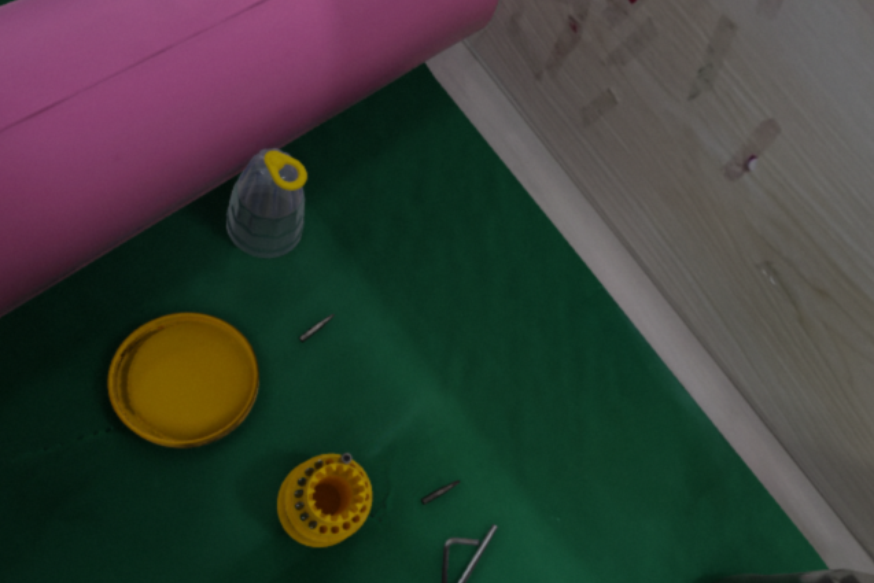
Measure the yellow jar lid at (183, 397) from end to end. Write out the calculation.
True size ≈ 8.0 cm
Opposite edges: (183, 312), (183, 448)
Apparent size = 448 - 312 = 136 px
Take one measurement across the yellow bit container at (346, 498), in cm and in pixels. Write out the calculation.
True size ≈ 4.8 cm
Opposite edges: (300, 464), (348, 536)
Apparent size = sqrt((348 - 300)^2 + (536 - 464)^2) = 87 px
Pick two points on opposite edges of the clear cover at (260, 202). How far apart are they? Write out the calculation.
True size ≈ 4.4 cm
Opposite edges: (230, 200), (304, 205)
Apparent size = sqrt((304 - 230)^2 + (205 - 200)^2) = 74 px
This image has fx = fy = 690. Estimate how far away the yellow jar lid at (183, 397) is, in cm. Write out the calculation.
Depth = focal length * true size / apparent size = 690 * 8.0 / 136 = 40.6 cm
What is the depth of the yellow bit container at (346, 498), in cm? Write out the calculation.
Depth = focal length * true size / apparent size = 690 * 4.8 / 87 = 38.1 cm
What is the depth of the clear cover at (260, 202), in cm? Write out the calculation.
Depth = focal length * true size / apparent size = 690 * 4.4 / 74 = 41.0 cm
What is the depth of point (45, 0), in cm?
34.0
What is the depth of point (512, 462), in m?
0.47
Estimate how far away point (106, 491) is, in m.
0.38
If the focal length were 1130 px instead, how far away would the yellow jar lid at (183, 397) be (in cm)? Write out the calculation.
Depth = focal length * true size / apparent size = 1130 * 8.0 / 136 = 66.5 cm
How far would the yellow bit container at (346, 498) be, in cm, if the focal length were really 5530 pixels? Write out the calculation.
Depth = focal length * true size / apparent size = 5530 * 4.8 / 87 = 305.1 cm
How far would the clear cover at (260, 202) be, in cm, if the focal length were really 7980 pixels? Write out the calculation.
Depth = focal length * true size / apparent size = 7980 * 4.4 / 74 = 474.5 cm
